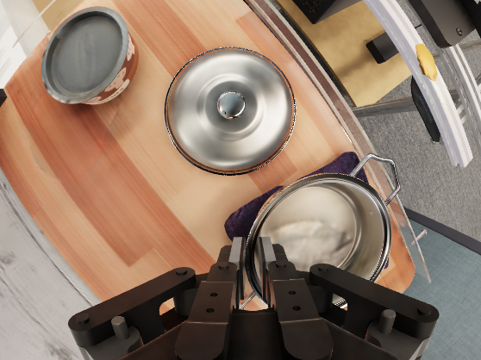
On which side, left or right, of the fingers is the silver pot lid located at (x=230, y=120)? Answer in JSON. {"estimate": "left"}
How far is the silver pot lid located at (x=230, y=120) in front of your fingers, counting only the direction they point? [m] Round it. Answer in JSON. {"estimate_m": 0.02}
